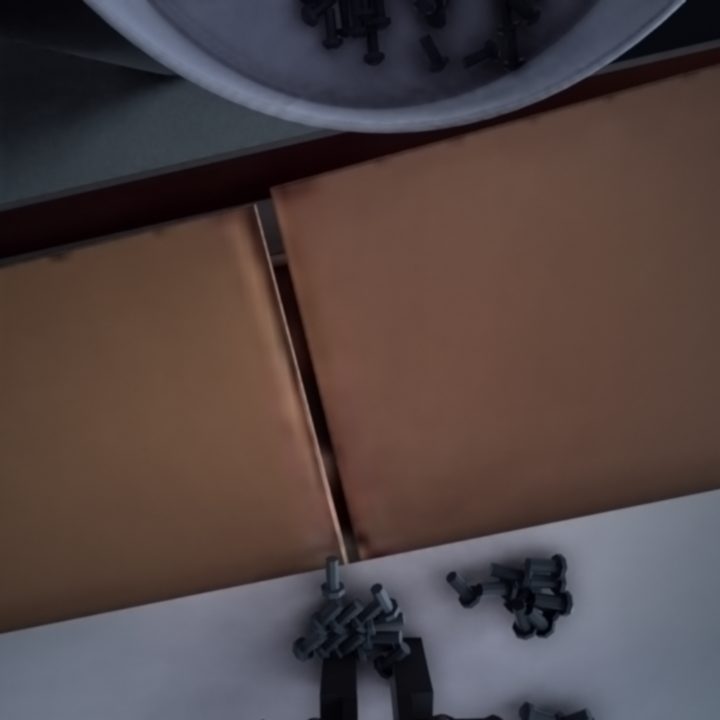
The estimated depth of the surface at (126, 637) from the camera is 16.5 cm.
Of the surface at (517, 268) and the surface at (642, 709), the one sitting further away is the surface at (642, 709).
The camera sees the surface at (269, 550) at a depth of 16.1 cm.
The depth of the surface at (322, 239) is 13.8 cm.
